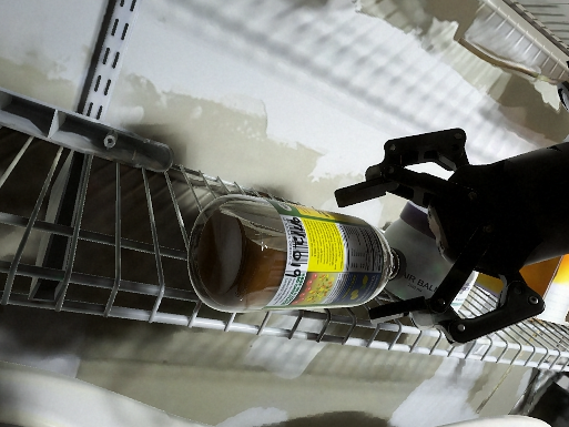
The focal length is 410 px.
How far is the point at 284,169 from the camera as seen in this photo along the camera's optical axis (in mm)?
610

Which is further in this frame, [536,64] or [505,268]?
[536,64]

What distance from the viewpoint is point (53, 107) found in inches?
15.35

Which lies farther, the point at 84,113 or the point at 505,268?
the point at 84,113

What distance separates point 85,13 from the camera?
455mm

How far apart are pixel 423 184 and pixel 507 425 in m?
0.50

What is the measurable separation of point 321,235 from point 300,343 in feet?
1.84

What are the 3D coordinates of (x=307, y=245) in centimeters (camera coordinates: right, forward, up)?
(1.4, 24.1, -1.9)

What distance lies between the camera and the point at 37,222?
0.869 feet

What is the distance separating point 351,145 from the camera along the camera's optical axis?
63.2cm

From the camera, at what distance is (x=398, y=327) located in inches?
13.60

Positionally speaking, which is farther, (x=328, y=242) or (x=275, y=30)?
(x=275, y=30)

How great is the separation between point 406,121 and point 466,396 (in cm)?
79.6

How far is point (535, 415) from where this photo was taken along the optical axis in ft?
4.09

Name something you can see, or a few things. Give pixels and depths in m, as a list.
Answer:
- bottle (257,253): 0.217 m

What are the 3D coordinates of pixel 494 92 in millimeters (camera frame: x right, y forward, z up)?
(354, 685, 204)

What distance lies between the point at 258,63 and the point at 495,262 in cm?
39.3

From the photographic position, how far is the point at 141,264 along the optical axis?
0.59 m
